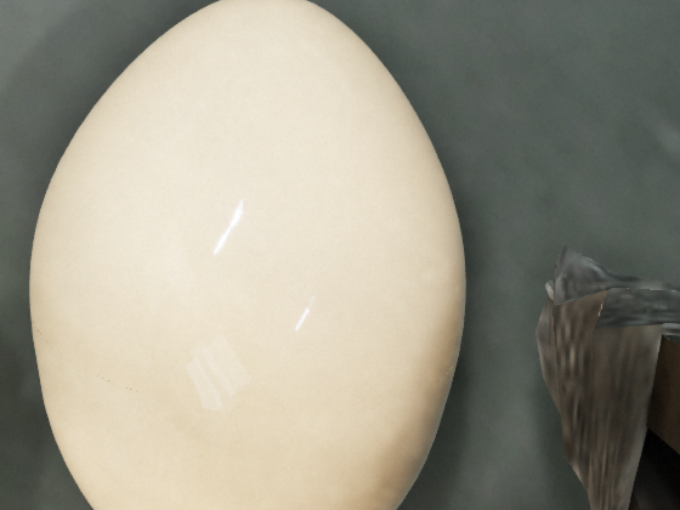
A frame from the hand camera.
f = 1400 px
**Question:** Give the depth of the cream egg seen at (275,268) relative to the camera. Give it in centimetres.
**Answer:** Its depth is about 12.2 cm.

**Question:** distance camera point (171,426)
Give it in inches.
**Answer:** It's 5.0 in away.

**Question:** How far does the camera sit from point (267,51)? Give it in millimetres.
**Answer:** 128 mm, roughly.

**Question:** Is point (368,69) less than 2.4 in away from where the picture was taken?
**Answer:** No.

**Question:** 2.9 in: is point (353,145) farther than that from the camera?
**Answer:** Yes.

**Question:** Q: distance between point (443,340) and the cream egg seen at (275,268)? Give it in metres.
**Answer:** Estimated: 0.020 m.

